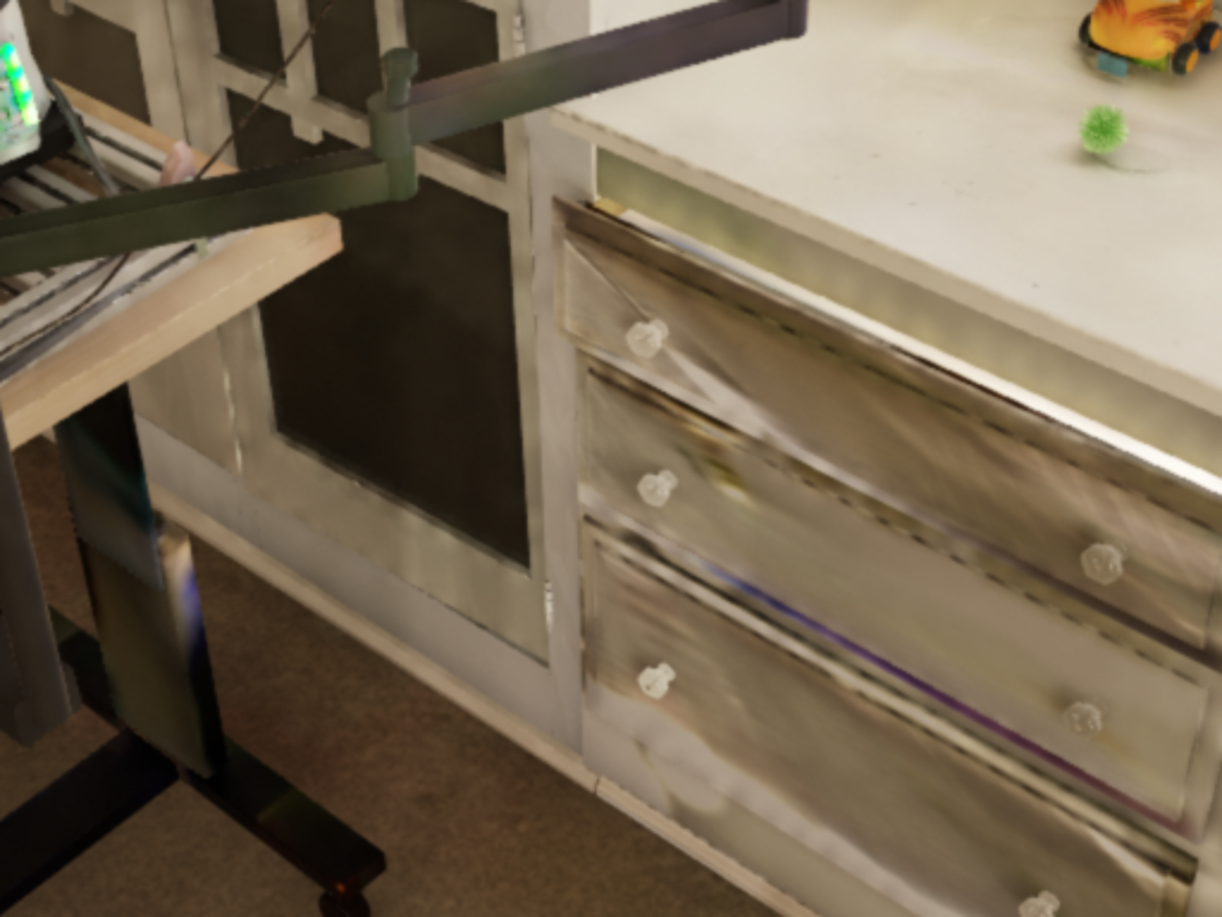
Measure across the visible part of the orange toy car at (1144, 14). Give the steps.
True size ≈ 10.4 cm
Opposite edges: (1083, 17), (1212, 12)
Size in the image = √((1212 - 1083)² + (17 - 12)²) = 129 px
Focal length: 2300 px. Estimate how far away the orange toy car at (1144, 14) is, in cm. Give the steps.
Depth = focal length · true size / size in the image = 2300 · 10.4 / 129 = 185.4 cm
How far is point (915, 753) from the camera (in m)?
2.052
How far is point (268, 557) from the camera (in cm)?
277.1
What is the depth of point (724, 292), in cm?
189.2
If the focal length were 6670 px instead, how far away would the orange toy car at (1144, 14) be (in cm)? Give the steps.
Depth = focal length · true size / size in the image = 6670 · 10.4 / 129 = 537.7 cm
